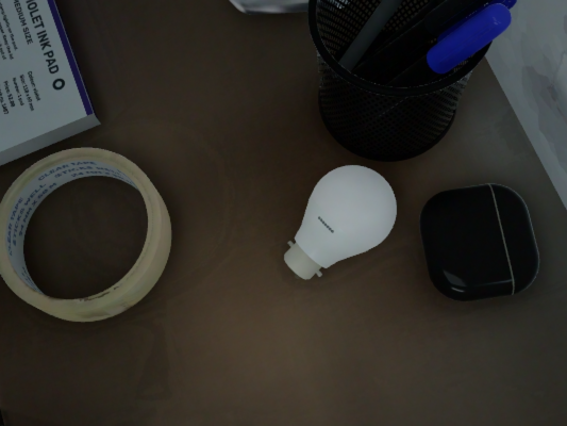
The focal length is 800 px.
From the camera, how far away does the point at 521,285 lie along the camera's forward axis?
408mm

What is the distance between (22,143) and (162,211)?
96 mm

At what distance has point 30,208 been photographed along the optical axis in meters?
0.45

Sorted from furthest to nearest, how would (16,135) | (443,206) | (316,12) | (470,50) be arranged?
(16,135) > (443,206) > (316,12) > (470,50)

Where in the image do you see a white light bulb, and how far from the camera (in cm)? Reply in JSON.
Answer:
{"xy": [348, 212], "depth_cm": 39.7}

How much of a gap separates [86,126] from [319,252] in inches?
6.31

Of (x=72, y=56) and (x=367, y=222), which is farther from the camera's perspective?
(x=72, y=56)

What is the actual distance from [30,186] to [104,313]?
8.2 cm

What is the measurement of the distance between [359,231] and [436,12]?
111 millimetres

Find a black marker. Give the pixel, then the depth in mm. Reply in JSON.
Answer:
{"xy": [392, 55], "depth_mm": 407}

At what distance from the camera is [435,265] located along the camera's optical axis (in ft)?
1.35

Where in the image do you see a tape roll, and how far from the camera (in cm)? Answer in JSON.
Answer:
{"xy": [139, 283], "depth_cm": 41.9}

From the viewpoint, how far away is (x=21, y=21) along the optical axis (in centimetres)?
47.9

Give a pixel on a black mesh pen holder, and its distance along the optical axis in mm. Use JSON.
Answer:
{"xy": [421, 126], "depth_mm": 409}

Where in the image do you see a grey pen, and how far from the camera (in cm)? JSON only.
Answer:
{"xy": [382, 18], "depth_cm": 41.7}

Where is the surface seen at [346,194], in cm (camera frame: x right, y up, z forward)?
(3.1, 0.9, 39.9)

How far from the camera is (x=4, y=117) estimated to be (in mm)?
461

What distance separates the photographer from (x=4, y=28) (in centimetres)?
47.9

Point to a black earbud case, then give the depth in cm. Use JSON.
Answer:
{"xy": [499, 262], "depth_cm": 40.8}

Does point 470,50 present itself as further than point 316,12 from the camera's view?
No

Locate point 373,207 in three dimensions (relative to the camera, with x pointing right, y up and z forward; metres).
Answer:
(0.045, 0.003, 0.399)

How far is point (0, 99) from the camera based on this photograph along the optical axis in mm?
465

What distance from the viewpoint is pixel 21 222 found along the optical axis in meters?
0.45
